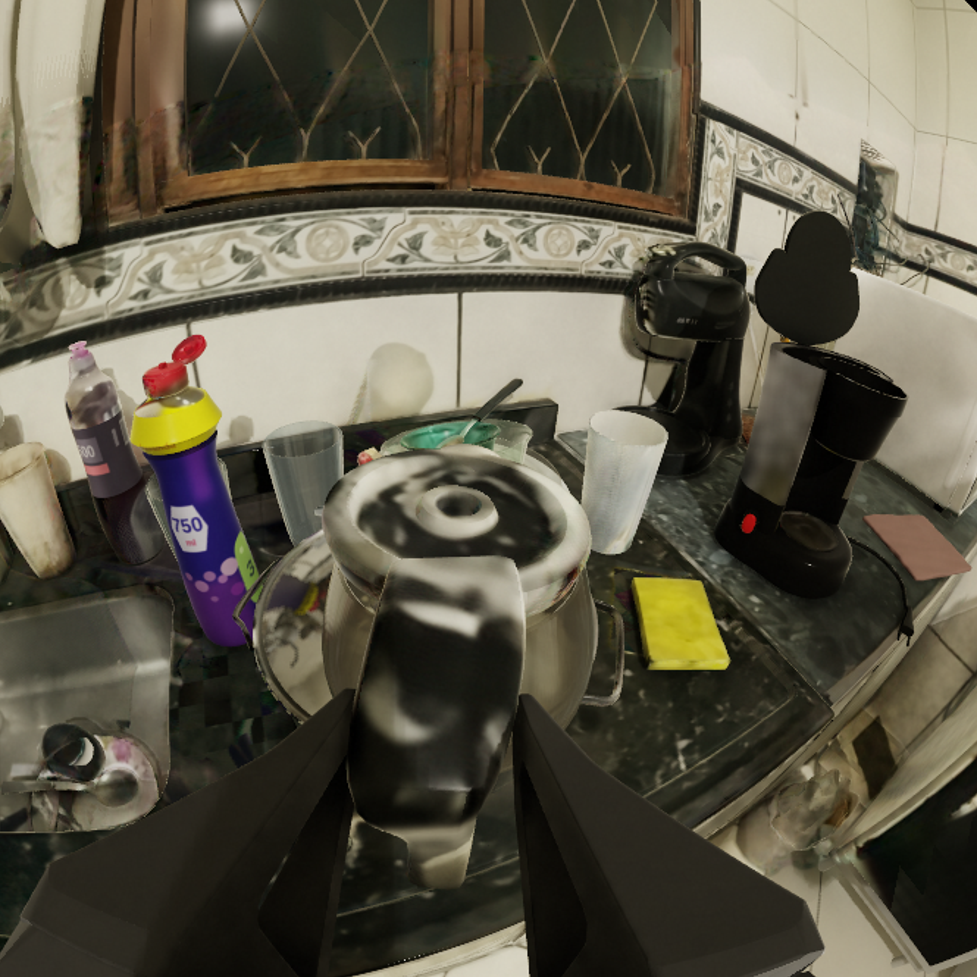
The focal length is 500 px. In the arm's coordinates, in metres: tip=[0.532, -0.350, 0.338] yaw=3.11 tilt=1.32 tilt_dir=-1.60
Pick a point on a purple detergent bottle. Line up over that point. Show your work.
Purple detergent bottle: pixel (219, 579)
Where the gripper would land: (442, 904)
Offset right in the image ≈ -0.196 m
Offset up in the image ≈ 0.220 m
Image right, in the arm's axes = (cos(yaw), sin(yaw)) = (cos(3.11), sin(3.11)) = (-1.000, 0.032)
Image up, in the arm's axes = (-sin(yaw), cos(yaw)) = (-0.032, -1.000)
Move = offset right · image right + offset up · image up = -0.196 · (-1.000, 0.032) + 0.220 · (-0.032, -1.000) = (0.189, -0.226) m
Goal = tip + move = (0.532, -0.350) + (0.189, -0.226) = (0.721, -0.576) m
Distance to move = √(0.189² + (-0.226)²) = 0.295 m
Already lined up (within 0.02 m)? 0.295 ≥ 0.02, so no
